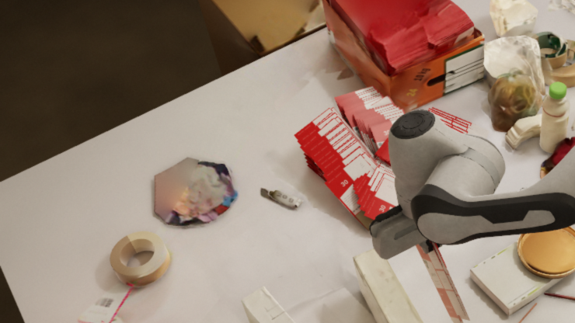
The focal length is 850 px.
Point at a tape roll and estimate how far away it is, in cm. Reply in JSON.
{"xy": [555, 62], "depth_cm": 216.9}
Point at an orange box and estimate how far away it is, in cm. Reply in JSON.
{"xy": [426, 88], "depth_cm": 216.6}
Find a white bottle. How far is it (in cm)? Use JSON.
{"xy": [549, 134], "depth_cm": 202.0}
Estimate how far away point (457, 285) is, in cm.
185.4
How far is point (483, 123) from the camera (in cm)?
215.2
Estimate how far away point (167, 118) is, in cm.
225.1
